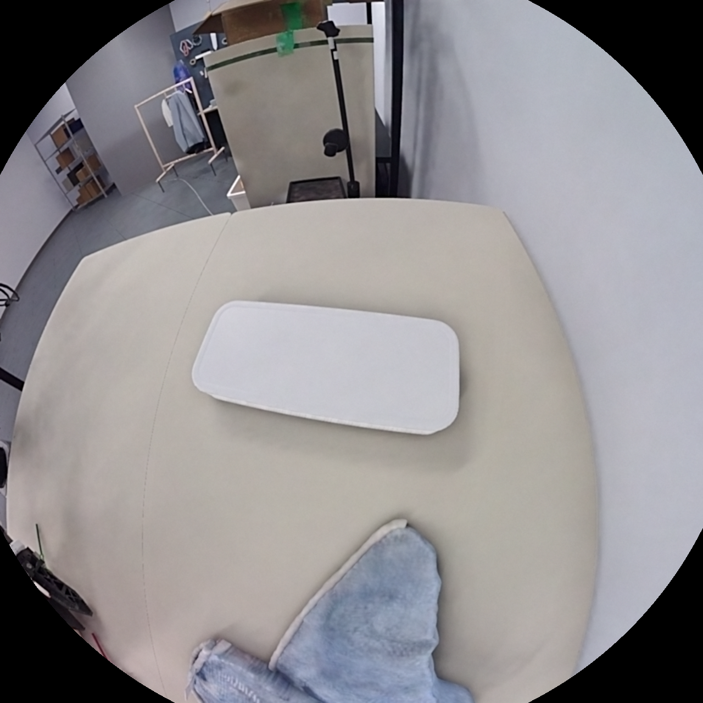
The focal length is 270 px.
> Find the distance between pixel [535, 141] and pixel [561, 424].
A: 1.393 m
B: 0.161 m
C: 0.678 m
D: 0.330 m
D
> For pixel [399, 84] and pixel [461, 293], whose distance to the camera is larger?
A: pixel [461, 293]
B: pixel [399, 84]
B
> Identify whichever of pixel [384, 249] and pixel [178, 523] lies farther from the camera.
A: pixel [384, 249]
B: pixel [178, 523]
A
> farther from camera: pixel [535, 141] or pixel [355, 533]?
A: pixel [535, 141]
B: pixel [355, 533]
A
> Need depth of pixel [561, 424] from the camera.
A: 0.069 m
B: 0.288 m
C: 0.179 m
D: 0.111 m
C
